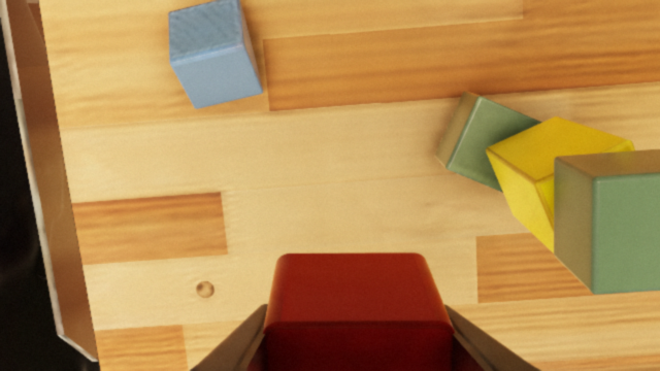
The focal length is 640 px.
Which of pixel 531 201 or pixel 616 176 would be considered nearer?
pixel 616 176

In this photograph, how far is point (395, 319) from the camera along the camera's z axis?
97mm

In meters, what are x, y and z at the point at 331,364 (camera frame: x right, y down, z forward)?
(0.000, 0.027, 0.098)

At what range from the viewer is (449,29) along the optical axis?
0.846 feet

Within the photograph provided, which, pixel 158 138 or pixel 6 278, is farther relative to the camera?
pixel 6 278

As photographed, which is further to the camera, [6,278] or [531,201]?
[6,278]

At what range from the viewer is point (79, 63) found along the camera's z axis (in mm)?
262

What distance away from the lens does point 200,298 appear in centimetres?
28.4

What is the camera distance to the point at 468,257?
0.278m

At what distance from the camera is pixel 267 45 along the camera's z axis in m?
0.260

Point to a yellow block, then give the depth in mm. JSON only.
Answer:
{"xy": [533, 194], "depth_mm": 185}

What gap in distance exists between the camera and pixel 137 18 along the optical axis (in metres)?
0.258

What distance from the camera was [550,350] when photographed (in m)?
0.288

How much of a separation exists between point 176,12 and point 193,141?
0.052m

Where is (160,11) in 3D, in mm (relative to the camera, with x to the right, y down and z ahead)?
(-68, -69, 257)

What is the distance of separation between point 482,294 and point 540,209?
10.6cm

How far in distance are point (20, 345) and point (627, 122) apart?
40.4 cm
